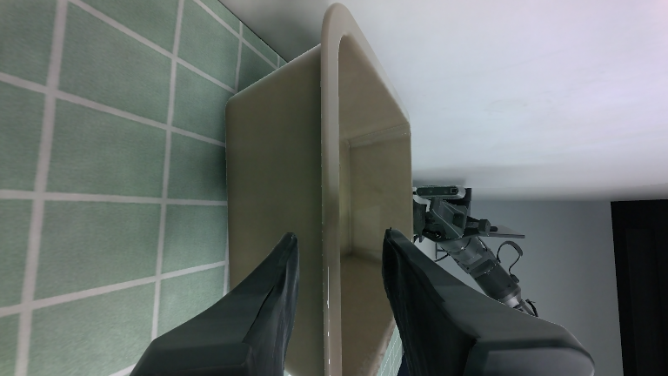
Compared with the jaws, is point (169, 146) on the left or the right? Answer: left
Compared with the jaws, is point (164, 22) on the left or the right? Answer: left
Compared with the jaws, is point (197, 134) on the left or the right? Answer: left
How far past the fingertips, in the pointing direction, is point (164, 22) in cm? Just the number. Answer: 7.2
